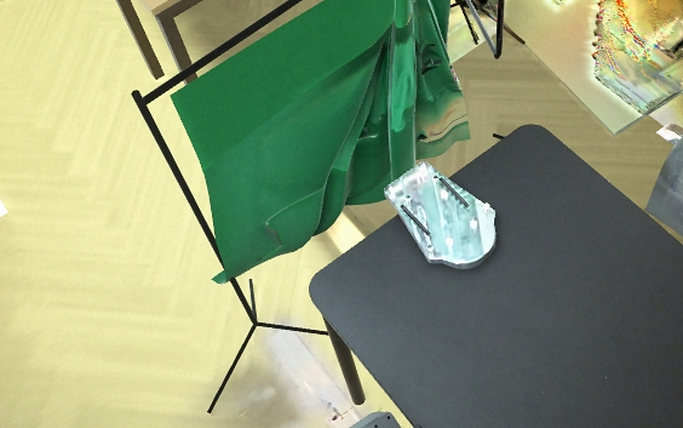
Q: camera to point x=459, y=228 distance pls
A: 1.83 metres
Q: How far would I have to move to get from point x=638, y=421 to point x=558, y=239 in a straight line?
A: 0.41 metres
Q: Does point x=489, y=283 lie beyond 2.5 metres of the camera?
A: no
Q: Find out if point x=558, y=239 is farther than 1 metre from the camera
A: yes
